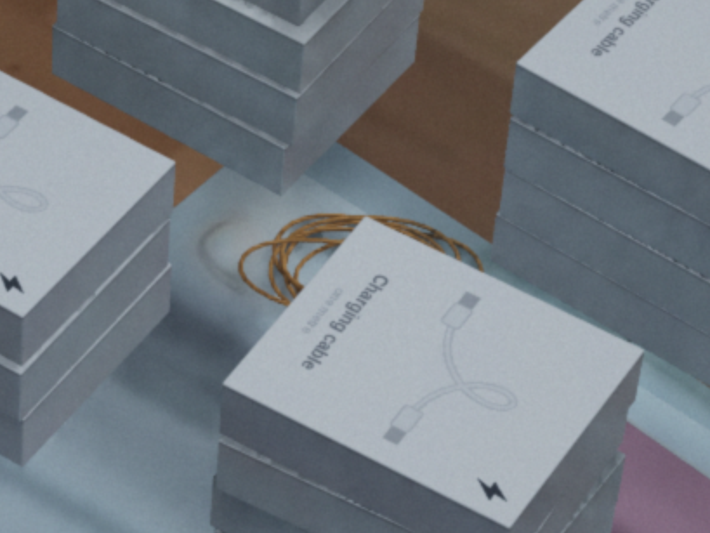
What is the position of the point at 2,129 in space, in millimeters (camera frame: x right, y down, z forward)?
(-92, -36, 1070)

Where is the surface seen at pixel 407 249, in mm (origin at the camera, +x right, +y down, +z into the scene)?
(13, -4, 1024)

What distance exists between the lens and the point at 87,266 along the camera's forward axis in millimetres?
1047

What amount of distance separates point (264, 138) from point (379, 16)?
0.047 m

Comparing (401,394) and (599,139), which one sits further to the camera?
(599,139)

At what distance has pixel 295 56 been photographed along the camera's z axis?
43.36 inches

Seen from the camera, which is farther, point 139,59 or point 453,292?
point 139,59

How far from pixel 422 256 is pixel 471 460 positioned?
6.7cm

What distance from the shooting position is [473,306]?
101.3cm

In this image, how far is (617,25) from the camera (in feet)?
3.549

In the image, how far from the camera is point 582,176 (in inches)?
42.53

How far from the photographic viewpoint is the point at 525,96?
107.6 cm

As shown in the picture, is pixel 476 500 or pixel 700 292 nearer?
pixel 476 500

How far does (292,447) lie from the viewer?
39.01 inches

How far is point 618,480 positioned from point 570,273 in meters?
0.088

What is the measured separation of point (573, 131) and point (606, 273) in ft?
0.153

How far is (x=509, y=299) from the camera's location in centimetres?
101.5
